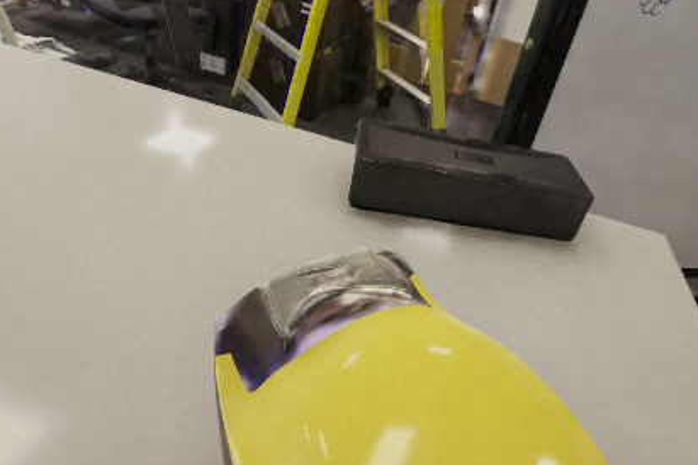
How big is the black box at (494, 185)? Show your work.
Real span ≈ 12.2 cm
Opposite edges: (351, 161), (592, 202)
Apparent span = √((592 - 351)² + (202 - 161)²) = 244 px
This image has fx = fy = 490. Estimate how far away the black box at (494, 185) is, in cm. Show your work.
Depth = focal length · real span / apparent span = 490 · 12.2 / 244 = 24.5 cm
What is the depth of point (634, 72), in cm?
67.7
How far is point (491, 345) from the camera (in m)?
0.078
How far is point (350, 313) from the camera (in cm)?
8.0
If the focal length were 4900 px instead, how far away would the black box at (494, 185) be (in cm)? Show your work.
Depth = focal length · real span / apparent span = 4900 · 12.2 / 244 = 245.0 cm
